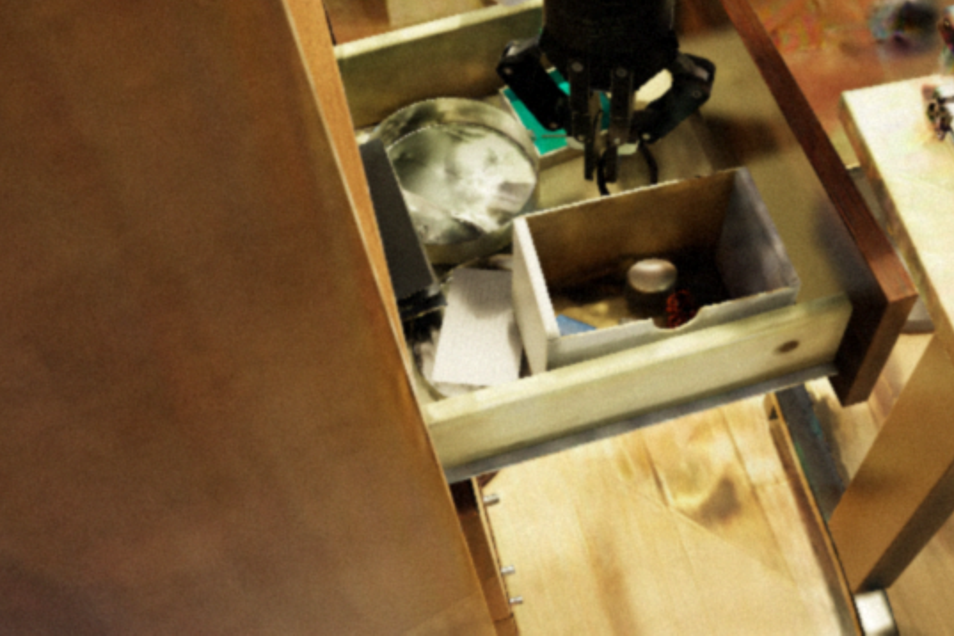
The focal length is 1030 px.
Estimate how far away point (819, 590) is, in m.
1.52
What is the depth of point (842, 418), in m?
1.66
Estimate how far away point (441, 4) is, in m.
2.25
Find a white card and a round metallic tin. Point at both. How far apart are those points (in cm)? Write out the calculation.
White card: pixel (480, 306), depth ≈ 66.5 cm
Round metallic tin: pixel (643, 290), depth ≈ 63.6 cm
Gap in the image plane ≈ 10.1 cm
Depth gap = 66.5 - 63.6 = 2.9 cm
Distance = √(gap in the image plane² + depth gap²) = √(10.1² + 2.9²) = 10.5 cm
